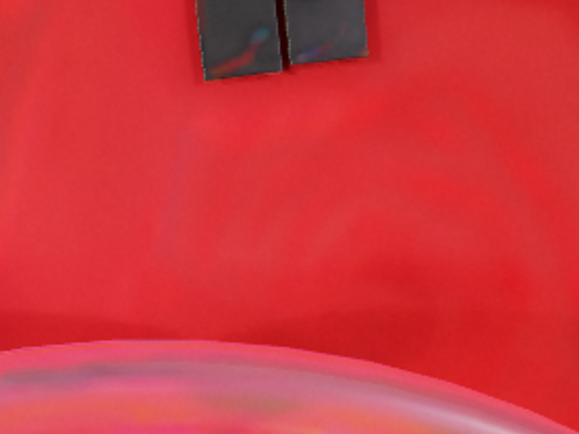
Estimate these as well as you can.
Measure how far the surface at 563,30 and the surface at 177,79 are from each other. (Unit: m)
I get 0.050 metres.
Measure how far the surface at 247,133 and the surface at 563,322 are from each other. (Unit: m)
I get 0.049 metres.
Measure how far the surface at 492,150 and the surface at 1,364 are from each other. (Unit: m)
I get 0.074 metres.
Under 0.06 metres from the camera, the surface at 563,322?
Nope
